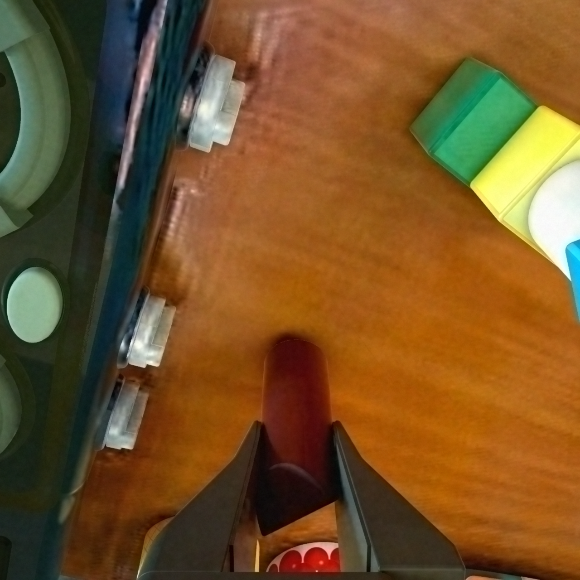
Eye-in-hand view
Does the gap between the lens and the dark red cylinder @ (x=308, y=464) exceed 400 millimetres? Write 1 for yes and 0 for no. 0
Does the gap between the lens and the spot at pixel (x=20, y=86) exceed 220 millimetres? Write 1 for yes and 0 for no. 0
Does the gap between the lens and the spot at pixel (x=526, y=536) exceed 770 millimetres? Write 1 for yes and 0 for no. 0
Does the gap between the lens and the yellow cube @ (x=515, y=191) exceed 100 millimetres? Write 1 for yes and 0 for no. 1
Does the gap between the lens and the stove knob @ (x=155, y=332) exceed 80 millimetres? Write 1 for yes and 0 for no. 1
Does the gap between the lens and the pale stove button @ (x=39, y=303) exceed 300 millimetres? Write 1 for yes and 0 for no. 0
Answer this for the image: the spot at pixel (x=170, y=440) closer to the camera than the spot at pixel (x=263, y=119)? Write 1 for yes and 0 for no. 0
Which sits further from the lens, the spot at pixel (x=513, y=487) or the spot at pixel (x=362, y=216)? Reply in plain English. The spot at pixel (x=513, y=487).
